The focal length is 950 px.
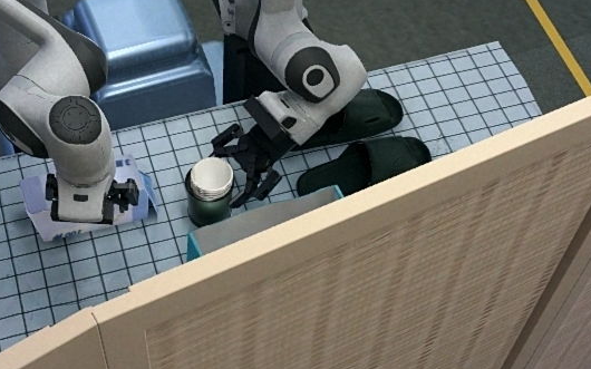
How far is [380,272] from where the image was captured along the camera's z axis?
70.8 cm

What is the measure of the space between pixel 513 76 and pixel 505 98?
0.067m

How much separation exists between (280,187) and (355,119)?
194mm

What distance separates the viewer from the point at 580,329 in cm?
116.3

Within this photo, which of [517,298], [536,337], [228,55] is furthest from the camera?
[228,55]

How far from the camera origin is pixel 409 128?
1.879m

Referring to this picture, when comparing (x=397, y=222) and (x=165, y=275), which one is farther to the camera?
(x=397, y=222)

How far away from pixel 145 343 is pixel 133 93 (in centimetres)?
142.2

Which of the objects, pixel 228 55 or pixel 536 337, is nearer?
pixel 536 337

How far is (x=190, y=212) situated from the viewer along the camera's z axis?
169.2cm

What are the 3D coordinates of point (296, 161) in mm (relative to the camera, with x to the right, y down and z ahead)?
(1, -45, 1809)

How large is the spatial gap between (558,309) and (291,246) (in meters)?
0.497

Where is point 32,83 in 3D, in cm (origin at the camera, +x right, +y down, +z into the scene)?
(-36.3, -14.0, 129.6)

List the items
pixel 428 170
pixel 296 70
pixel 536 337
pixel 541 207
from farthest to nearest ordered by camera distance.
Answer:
pixel 296 70
pixel 536 337
pixel 541 207
pixel 428 170

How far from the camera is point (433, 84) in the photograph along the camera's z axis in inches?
76.91

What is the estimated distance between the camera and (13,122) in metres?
1.284

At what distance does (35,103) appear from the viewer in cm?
127.2

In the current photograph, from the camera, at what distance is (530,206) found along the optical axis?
75.8 centimetres

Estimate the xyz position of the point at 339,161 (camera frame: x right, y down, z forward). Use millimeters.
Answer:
(83, -44, 1788)

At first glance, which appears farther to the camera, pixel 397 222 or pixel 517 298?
pixel 517 298

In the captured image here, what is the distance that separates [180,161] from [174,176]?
0.123ft

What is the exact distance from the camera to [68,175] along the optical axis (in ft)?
4.397

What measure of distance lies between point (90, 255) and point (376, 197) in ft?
3.734
